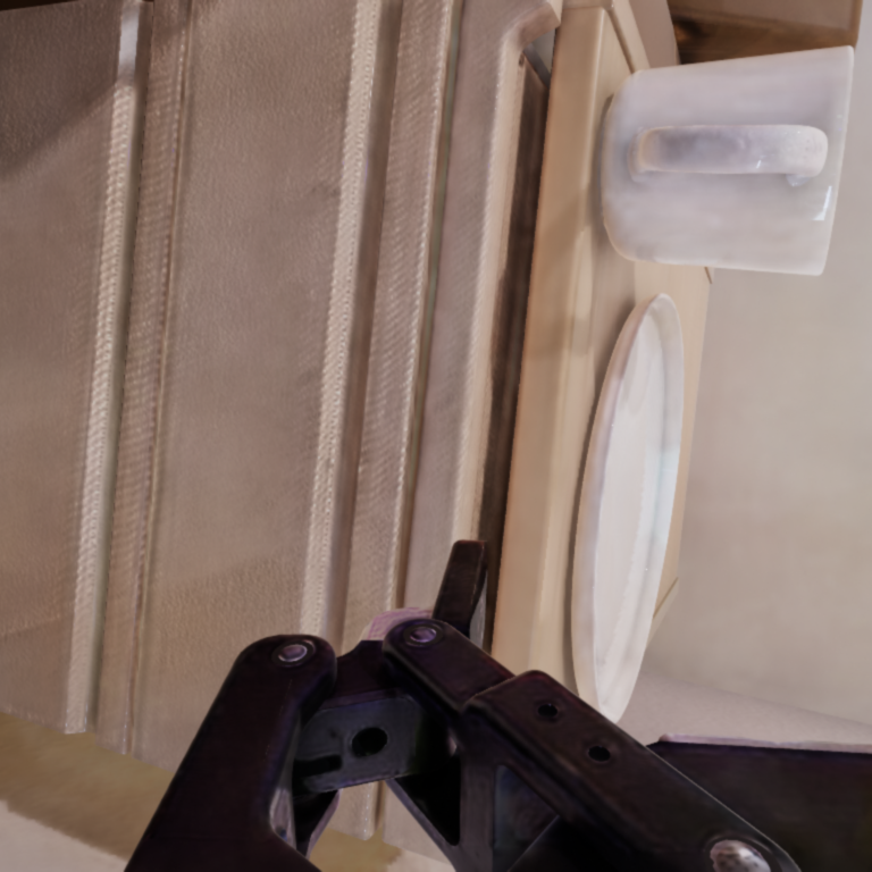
In gripper coordinates, the offset from the fingertips to the point at x=274, y=299 is 0.16 m to the left, 0.05 m up and 0.17 m forward.
To center the point at x=593, y=378 on the tool axis, the gripper moves 0.01 m to the left and 0.01 m up.
In gripper coordinates, the vertical delta from the gripper's pointing axis to the cup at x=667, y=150 is 0.11 m up.
Along where the gripper points, the separation between its tips and the plate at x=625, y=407 is 0.24 m.
The remaining forward travel before the fingers are even with the cup is 0.12 m.
Counting only the direction the gripper points, the point at x=593, y=378 is ahead of the jaw tips by 0.18 m.
